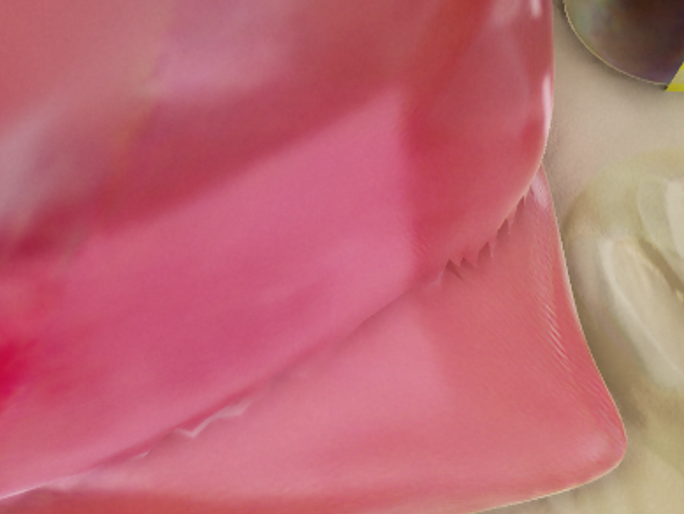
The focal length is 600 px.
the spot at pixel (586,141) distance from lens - 17.2 cm
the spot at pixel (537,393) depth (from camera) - 13.5 cm
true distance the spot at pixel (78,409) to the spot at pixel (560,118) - 14.5 cm
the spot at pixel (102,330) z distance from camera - 10.9 cm
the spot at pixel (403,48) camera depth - 10.8 cm
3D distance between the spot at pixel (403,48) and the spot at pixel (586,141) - 9.1 cm
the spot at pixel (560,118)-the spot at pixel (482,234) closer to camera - The spot at pixel (482,234)
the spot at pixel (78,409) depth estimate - 11.7 cm
